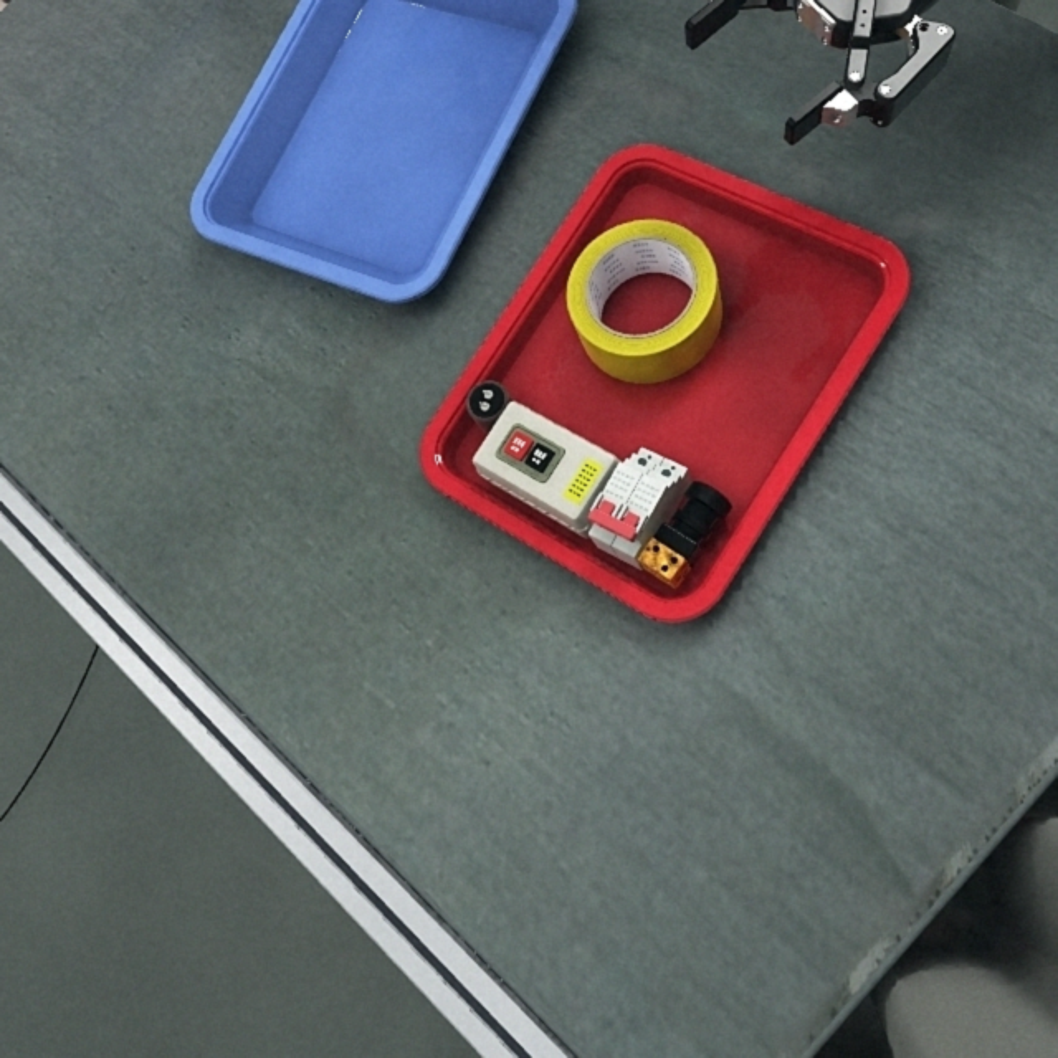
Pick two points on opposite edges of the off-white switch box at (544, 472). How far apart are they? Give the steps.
Physical size ≈ 6.1 cm
Edges: (527, 503), (569, 431)
Apparent size = √((569 − 527)² + (503 − 431)²) = 83 px
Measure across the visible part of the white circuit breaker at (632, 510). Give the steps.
Physical size ≈ 7.9 cm
Edges: (609, 553), (662, 456)
Apparent size = √((662 − 609)² + (553 − 456)²) = 111 px
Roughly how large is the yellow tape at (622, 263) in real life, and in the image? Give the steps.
Physical size ≈ 11.9 cm
Edges: (620, 225), (671, 378)
Apparent size = √((671 − 620)² + (378 − 225)²) = 161 px
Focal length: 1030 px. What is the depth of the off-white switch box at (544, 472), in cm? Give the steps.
Depth = focal length × physical size ÷ apparent size = 1030 × 6.1 ÷ 83 = 75.7 cm
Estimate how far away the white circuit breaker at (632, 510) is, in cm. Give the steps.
Depth = focal length × physical size ÷ apparent size = 1030 × 7.9 ÷ 111 = 73.3 cm
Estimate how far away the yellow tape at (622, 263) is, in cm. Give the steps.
Depth = focal length × physical size ÷ apparent size = 1030 × 11.9 ÷ 161 = 76.1 cm
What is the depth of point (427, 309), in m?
0.853
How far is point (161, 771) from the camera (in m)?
1.630
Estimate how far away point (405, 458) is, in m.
0.821
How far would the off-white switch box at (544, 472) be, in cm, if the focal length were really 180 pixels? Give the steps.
Depth = focal length × physical size ÷ apparent size = 180 × 6.1 ÷ 83 = 13.2 cm
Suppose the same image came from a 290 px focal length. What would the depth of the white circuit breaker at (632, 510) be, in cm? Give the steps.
Depth = focal length × physical size ÷ apparent size = 290 × 7.9 ÷ 111 = 20.6 cm
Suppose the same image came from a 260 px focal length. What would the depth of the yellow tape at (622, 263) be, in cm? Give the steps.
Depth = focal length × physical size ÷ apparent size = 260 × 11.9 ÷ 161 = 19.2 cm
